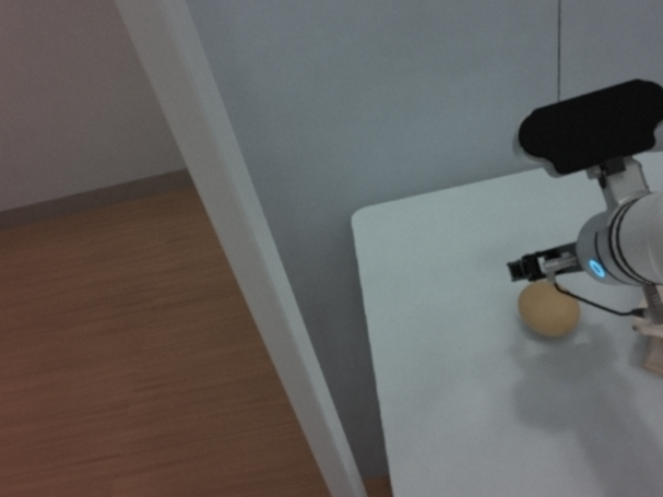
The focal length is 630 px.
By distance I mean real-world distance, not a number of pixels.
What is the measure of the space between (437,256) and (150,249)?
1.646m

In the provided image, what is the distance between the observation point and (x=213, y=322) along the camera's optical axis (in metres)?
1.904

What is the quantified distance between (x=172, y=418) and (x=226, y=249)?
4.689 ft

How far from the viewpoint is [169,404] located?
1701 millimetres

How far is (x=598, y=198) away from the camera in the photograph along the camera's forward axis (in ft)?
2.722

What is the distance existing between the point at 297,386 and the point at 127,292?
5.901 feet

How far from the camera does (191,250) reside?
220.3 cm

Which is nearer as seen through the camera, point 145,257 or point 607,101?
point 607,101

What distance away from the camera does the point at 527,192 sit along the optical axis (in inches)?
34.25

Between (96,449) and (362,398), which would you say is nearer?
(362,398)

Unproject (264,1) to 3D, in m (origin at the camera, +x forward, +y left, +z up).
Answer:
(0.739, 0.078, 0.287)

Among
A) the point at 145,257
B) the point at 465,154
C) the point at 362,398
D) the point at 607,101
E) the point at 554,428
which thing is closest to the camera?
the point at 607,101

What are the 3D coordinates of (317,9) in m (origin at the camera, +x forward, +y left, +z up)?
(0.749, 0.017, 0.282)

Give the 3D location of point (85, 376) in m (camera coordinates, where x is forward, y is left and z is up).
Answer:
(1.853, 0.717, -0.373)

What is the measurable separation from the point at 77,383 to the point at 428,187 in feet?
4.448

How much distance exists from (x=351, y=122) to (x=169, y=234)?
158.9cm

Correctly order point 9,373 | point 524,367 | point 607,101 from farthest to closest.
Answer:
1. point 9,373
2. point 524,367
3. point 607,101

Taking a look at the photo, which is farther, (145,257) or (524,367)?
(145,257)

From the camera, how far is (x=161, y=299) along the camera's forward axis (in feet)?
6.690

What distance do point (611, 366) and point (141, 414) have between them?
136.2 centimetres

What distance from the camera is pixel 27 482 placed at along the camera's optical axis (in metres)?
1.612

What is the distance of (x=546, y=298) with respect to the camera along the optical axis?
655 millimetres

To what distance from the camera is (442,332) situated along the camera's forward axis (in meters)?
0.717
